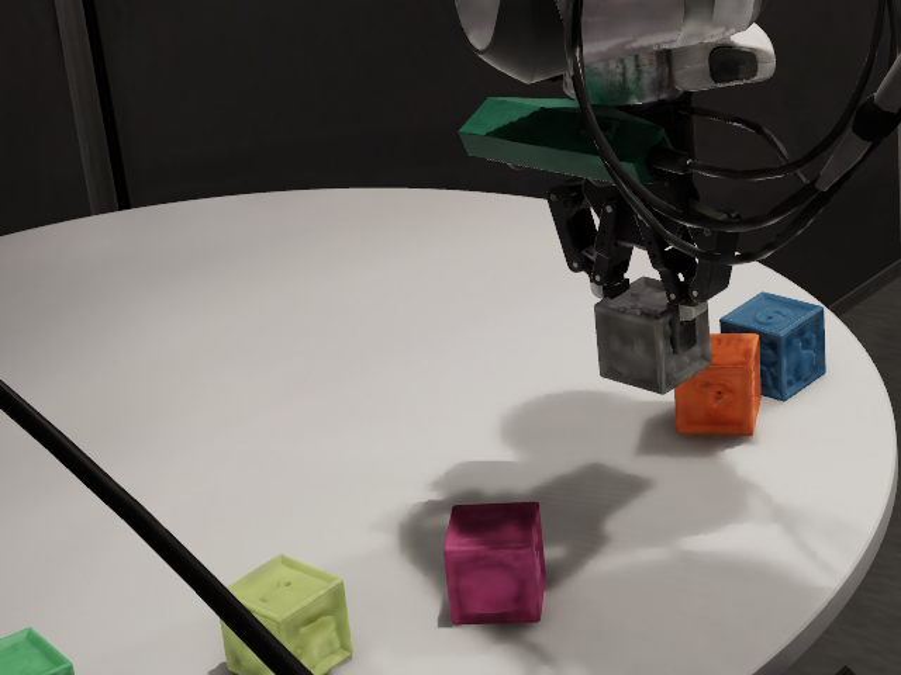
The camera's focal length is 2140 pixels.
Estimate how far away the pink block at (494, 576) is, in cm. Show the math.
Actual span ≈ 7.4 cm
Opposite edges: (492, 503), (496, 624)
Apparent span = √((496 − 492)² + (624 − 503)²) = 121 px
Depth = focal length × actual span ÷ apparent span = 2140 × 7.4 ÷ 121 = 130.9 cm
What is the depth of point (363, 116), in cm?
247.8
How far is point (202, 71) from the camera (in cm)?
227.2
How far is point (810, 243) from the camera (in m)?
3.30
